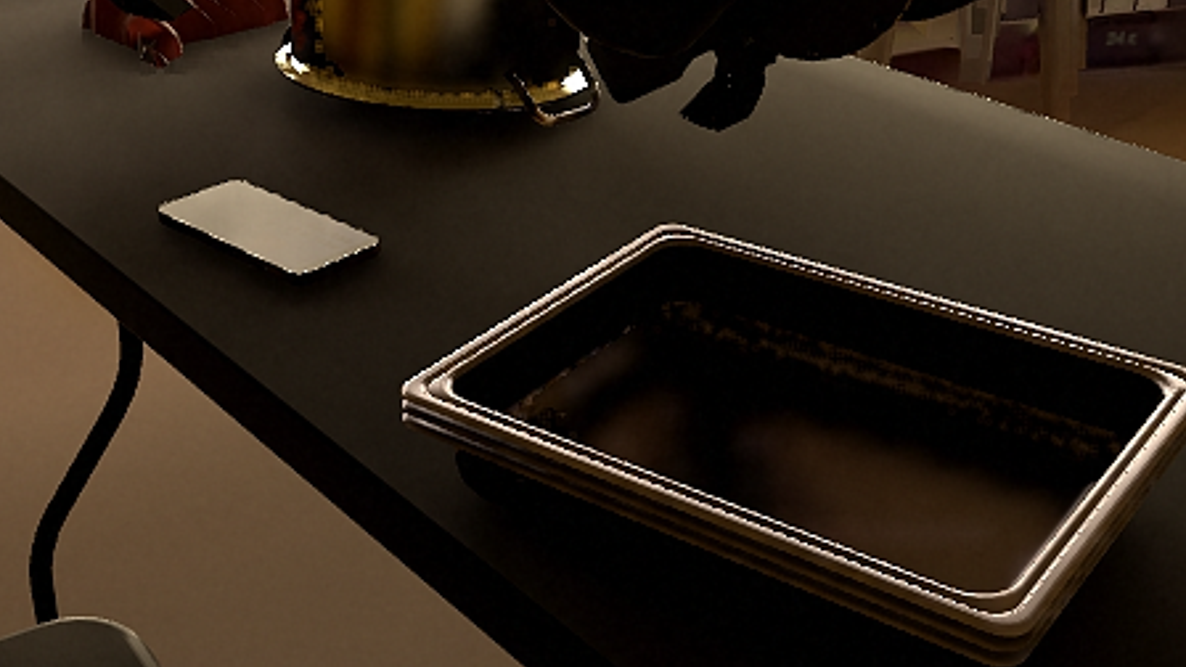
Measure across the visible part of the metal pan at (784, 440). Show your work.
Real span ≈ 32.1 cm
Edges: (492, 330), (1122, 510)
Apparent span = √((1122 - 492)² + (510 - 330)²) = 655 px
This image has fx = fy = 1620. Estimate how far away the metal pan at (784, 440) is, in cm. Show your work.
Distance from the camera = focal length × real span / apparent span = 1620 × 32.1 / 655 = 79.4 cm
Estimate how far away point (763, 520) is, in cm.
70.7
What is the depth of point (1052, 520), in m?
0.790
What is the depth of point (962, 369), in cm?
88.0
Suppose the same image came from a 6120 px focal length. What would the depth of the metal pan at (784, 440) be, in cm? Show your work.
Distance from the camera = focal length × real span / apparent span = 6120 × 32.1 / 655 = 299.9 cm
